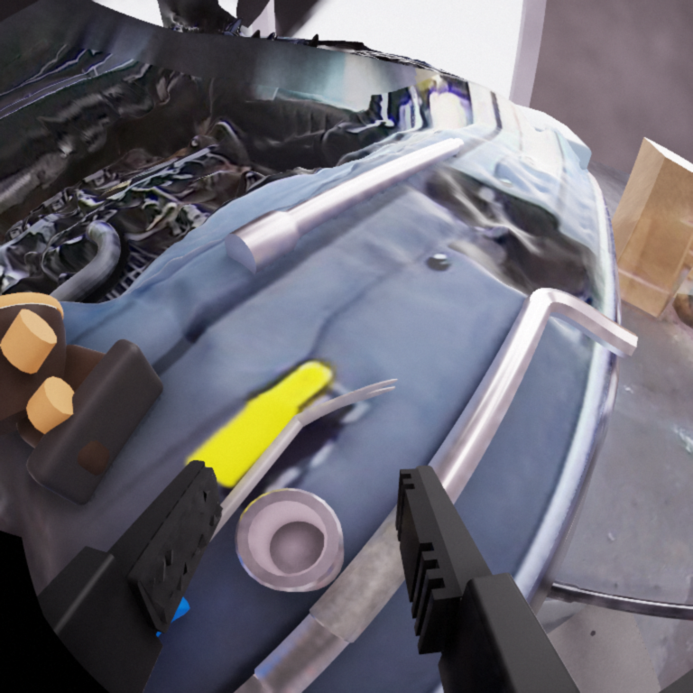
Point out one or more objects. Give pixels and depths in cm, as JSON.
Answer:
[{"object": "silver extension bar", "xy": [272, 235], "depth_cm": 15.1}, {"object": "silver socket", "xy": [272, 525], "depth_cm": 8.3}, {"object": "thick engine hose", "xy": [102, 272], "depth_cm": 29.1}, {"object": "thin dark rod", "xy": [575, 592], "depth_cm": 43.0}]

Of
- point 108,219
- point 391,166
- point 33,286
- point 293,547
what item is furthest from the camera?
point 108,219

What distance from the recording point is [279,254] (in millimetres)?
158

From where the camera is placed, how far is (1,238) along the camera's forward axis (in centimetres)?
39.3

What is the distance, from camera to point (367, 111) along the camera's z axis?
1.476 feet

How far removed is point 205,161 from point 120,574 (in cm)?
52.3

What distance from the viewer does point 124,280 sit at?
0.319 meters

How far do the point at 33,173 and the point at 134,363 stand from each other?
760mm

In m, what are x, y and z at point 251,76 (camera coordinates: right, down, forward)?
(-0.160, -0.454, 0.453)

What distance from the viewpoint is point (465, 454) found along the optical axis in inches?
4.18

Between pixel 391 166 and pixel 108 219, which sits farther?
pixel 108 219

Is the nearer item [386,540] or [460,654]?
[460,654]

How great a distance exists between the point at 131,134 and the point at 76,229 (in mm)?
339

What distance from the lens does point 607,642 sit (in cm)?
36.1

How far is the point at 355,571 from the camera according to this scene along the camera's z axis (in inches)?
3.33

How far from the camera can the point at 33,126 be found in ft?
1.192

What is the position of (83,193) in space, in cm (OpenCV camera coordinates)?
(-39.1, -22.7, 38.4)

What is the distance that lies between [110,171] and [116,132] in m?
0.121
